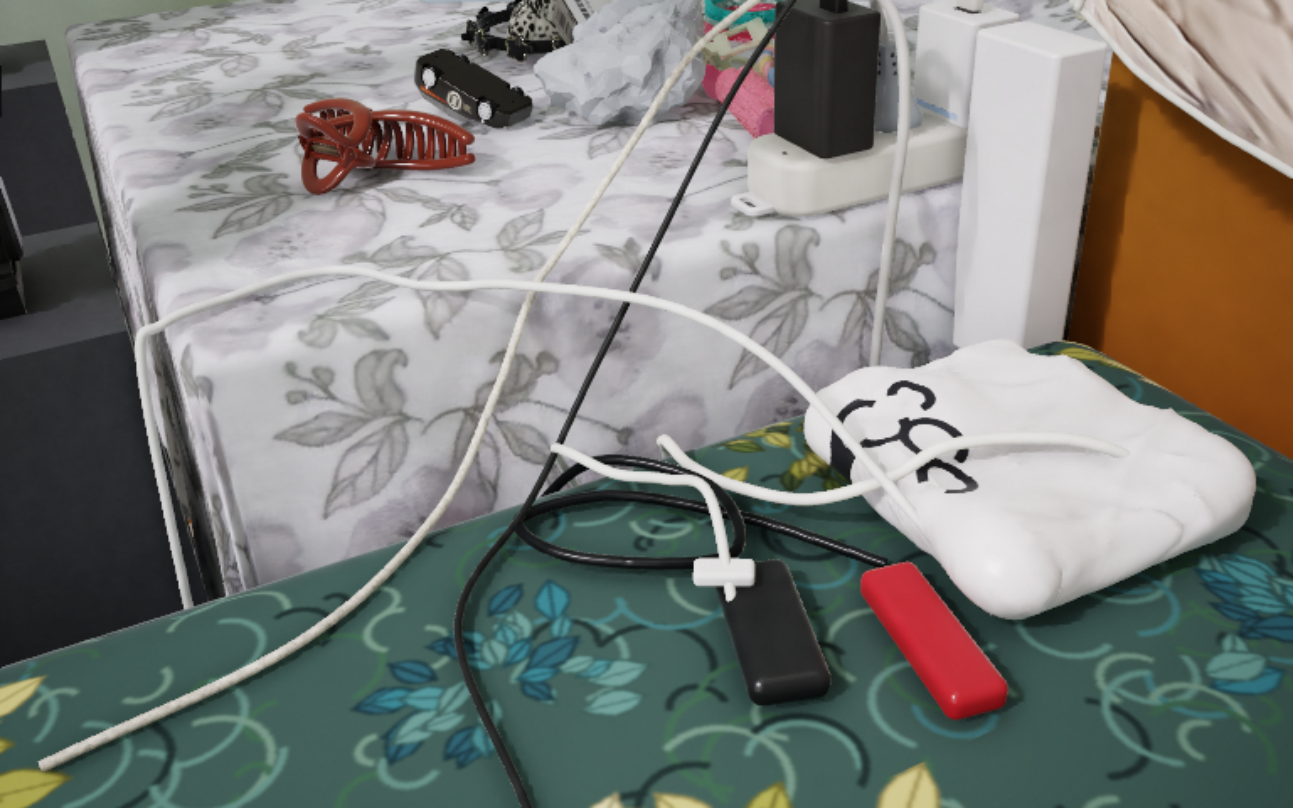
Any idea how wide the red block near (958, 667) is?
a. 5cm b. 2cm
b
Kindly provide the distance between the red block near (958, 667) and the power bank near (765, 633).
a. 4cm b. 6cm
b
